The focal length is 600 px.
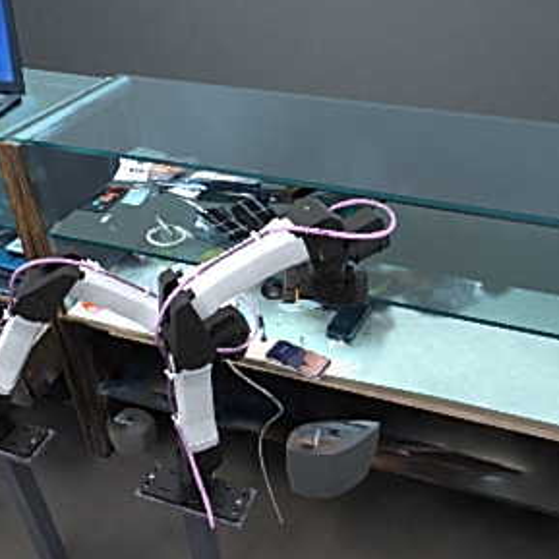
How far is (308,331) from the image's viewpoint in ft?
4.824

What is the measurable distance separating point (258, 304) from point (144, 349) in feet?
1.696

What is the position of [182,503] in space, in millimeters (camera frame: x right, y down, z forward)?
(-173, 407, 1083)

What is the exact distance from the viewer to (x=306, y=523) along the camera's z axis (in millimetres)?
1711

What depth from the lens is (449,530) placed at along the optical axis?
5.518 feet

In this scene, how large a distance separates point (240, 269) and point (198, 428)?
305 millimetres

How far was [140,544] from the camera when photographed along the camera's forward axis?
1671mm

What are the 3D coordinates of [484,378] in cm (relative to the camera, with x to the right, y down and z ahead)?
(46.0, 22.5, 133.3)

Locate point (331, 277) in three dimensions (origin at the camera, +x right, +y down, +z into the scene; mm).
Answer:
(81, 0, 928)

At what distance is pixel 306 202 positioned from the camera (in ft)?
2.905

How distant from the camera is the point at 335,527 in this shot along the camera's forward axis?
170.0cm

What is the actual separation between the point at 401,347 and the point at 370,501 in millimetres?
604

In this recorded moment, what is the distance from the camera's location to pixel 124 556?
1.644 m

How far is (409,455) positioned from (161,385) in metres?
0.727

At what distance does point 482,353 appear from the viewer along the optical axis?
1399 mm

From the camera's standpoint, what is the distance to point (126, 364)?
1834 millimetres
